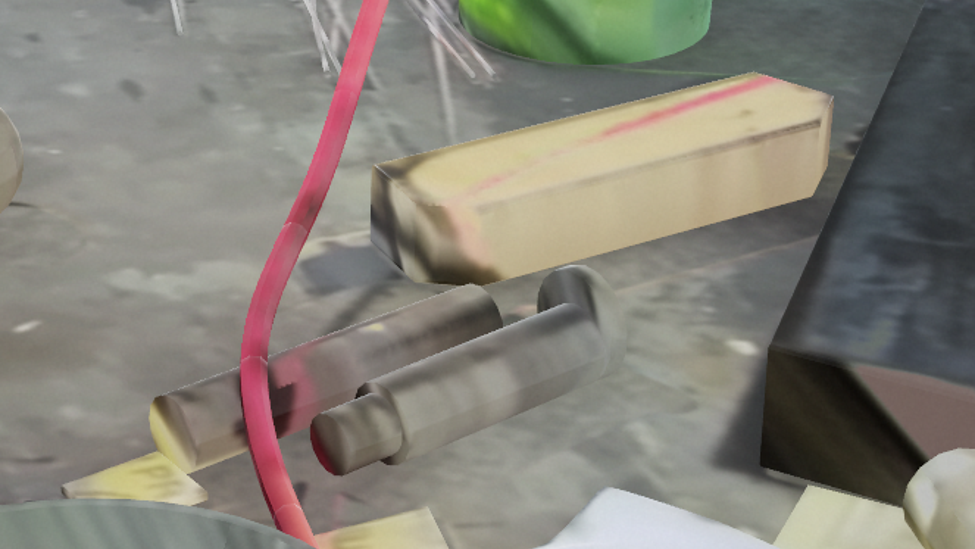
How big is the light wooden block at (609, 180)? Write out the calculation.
Real span ≈ 9.7 cm
Edge pixels: (370, 239), (830, 127)
Span in the image = √((830 − 370)² + (239 − 127)²) = 473 px
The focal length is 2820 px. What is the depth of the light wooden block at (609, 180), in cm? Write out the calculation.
Depth = focal length × real span / span in the image = 2820 × 9.7 / 473 = 57.8 cm
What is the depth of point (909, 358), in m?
0.47
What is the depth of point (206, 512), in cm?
40.8
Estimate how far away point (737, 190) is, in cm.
56.5
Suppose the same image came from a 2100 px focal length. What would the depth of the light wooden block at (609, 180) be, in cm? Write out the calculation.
Depth = focal length × real span / span in the image = 2100 × 9.7 / 473 = 43.1 cm
